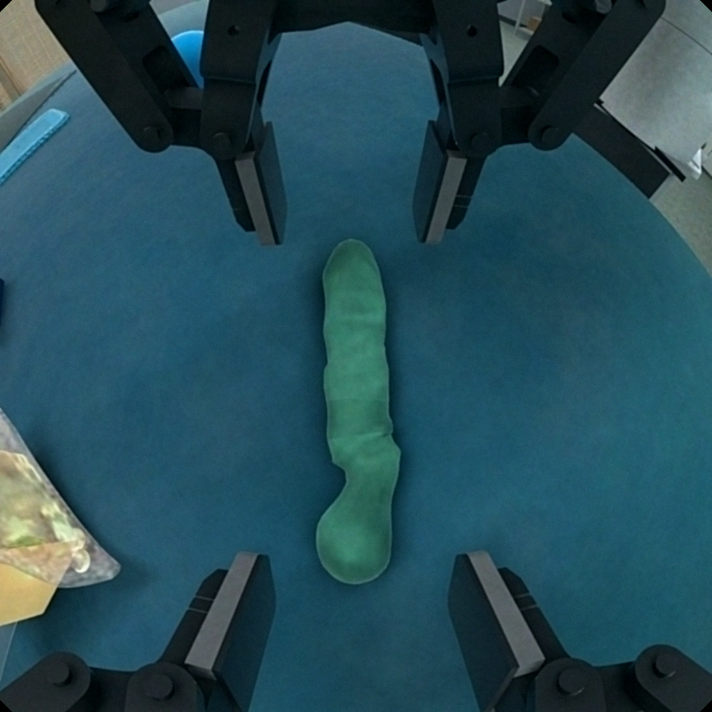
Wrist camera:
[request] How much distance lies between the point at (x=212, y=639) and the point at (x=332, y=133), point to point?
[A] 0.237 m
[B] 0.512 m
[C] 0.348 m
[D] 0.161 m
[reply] A
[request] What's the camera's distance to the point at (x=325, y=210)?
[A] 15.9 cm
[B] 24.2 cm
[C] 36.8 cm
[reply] A
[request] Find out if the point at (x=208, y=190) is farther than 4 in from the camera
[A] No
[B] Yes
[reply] B
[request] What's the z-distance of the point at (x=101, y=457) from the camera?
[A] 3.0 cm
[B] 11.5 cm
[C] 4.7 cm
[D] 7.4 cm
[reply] B
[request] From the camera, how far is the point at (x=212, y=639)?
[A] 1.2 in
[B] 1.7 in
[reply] B
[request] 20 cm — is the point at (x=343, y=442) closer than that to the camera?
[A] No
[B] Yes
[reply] B
